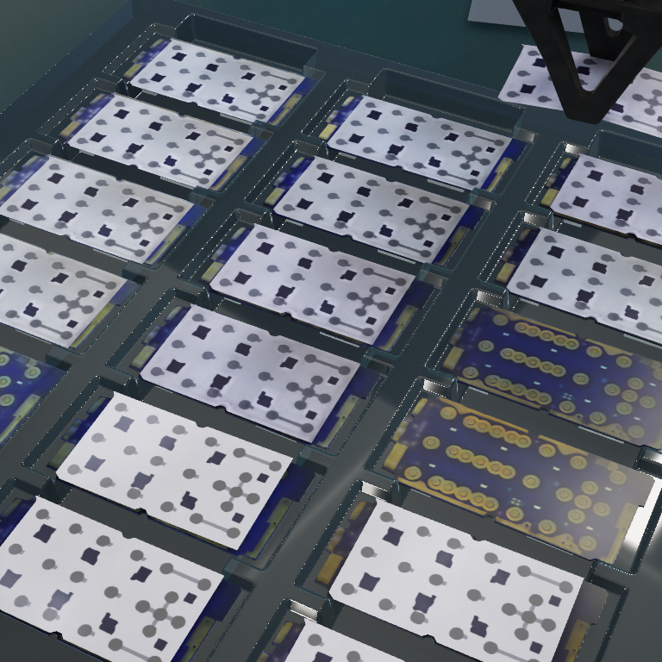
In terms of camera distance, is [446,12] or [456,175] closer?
[456,175]

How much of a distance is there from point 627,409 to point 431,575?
0.358 feet

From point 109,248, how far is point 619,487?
239 millimetres

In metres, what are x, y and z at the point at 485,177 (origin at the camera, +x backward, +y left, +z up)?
(-0.571, -0.071, 0.071)

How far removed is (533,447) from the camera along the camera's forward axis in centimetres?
46.4

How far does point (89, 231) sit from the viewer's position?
54.7 cm

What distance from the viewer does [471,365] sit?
1.614 feet

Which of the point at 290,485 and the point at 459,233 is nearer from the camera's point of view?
the point at 290,485

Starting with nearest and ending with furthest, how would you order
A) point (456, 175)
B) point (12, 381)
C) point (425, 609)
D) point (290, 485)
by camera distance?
point (425, 609)
point (290, 485)
point (12, 381)
point (456, 175)

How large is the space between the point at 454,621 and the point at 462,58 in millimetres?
347

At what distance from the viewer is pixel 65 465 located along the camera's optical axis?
457 mm

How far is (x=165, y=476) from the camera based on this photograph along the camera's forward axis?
0.45 meters

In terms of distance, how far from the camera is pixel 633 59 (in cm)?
48.6

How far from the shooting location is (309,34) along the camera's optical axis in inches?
26.57

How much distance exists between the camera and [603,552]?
0.43 meters

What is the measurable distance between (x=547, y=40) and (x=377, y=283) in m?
0.12

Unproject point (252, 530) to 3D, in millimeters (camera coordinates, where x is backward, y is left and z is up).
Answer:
(-439, 28, -71)
